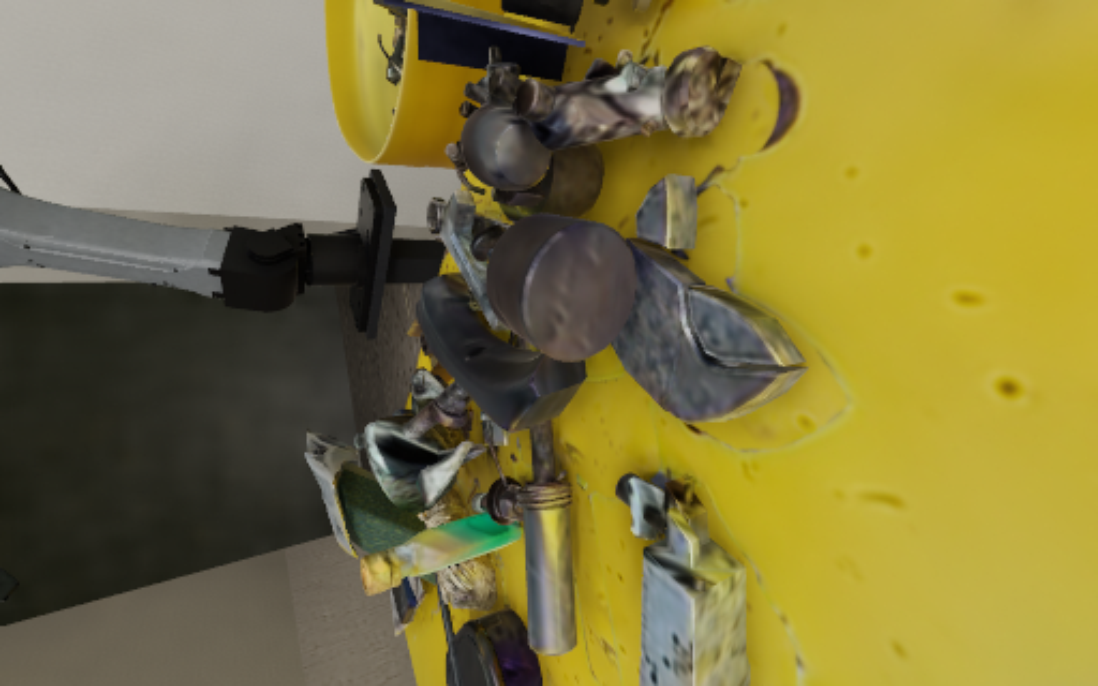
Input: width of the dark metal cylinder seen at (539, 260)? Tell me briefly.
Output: Around 5.8 cm across.
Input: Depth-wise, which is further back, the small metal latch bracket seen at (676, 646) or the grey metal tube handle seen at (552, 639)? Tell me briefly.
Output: Farther: the grey metal tube handle
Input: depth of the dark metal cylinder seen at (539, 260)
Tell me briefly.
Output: Somewhere near 15.7 cm.
